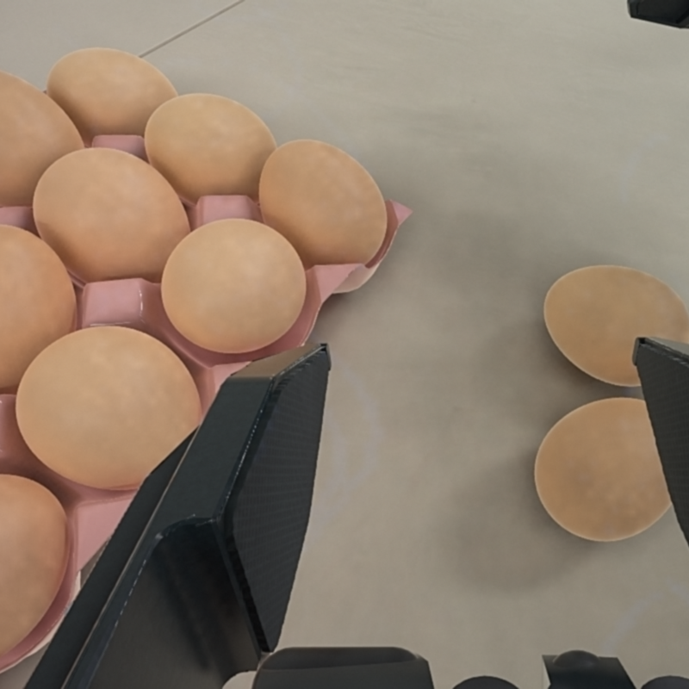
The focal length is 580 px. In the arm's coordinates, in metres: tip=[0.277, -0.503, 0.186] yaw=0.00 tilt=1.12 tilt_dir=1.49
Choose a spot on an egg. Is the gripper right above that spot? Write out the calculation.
Egg: at (610, 301)
Where the gripper would land: (419, 500)
Error right in the picture ≈ 0.061 m
Error up in the picture ≈ 0.060 m
Picture right, in the arm's axes = (cos(yaw), sin(yaw)) = (cos(0.00), sin(0.00)) = (1.000, 0.000)
Picture up, in the arm's axes = (-sin(yaw), cos(yaw)) = (0.000, 1.000)
Move = error right × picture right + error up × picture up = 0.061 × (1.000, 0.000) + 0.060 × (0.000, 1.000) = (0.061, 0.060) m
Target = tip + move = (0.277, -0.503) + (0.061, 0.060) = (0.338, -0.443) m
Distance to move = √(0.061² + 0.060²) = 0.086 m
Lined up (within 0.02 m)? 0.086 ≥ 0.02, so no
